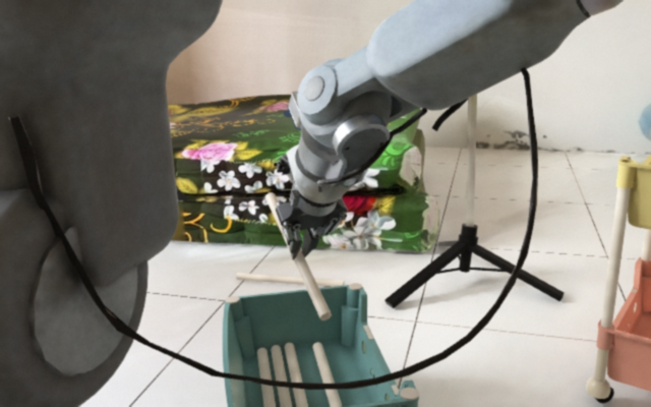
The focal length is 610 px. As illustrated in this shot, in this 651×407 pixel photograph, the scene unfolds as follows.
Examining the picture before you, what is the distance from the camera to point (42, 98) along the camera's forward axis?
335 mm

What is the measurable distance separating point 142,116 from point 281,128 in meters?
1.323

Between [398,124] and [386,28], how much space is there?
1.286 m

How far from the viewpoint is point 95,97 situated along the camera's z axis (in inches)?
14.29

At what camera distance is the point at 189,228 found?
160.1 cm

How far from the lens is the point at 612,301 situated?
887mm

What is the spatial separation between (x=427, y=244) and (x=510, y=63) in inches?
38.38

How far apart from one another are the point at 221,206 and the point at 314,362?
0.711 m

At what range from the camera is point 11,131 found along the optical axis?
13.25 inches

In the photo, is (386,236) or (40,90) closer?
(40,90)

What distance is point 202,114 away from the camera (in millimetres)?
2122

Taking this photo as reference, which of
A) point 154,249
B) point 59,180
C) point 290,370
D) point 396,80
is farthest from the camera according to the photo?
point 290,370

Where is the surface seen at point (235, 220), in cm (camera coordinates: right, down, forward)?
(-23.1, 4.3, 157.4)

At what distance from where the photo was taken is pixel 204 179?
1.559 metres

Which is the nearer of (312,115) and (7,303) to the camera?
(7,303)

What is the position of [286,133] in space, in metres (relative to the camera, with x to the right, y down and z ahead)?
(-0.107, -0.190, 1.675)

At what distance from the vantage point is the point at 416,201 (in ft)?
4.875
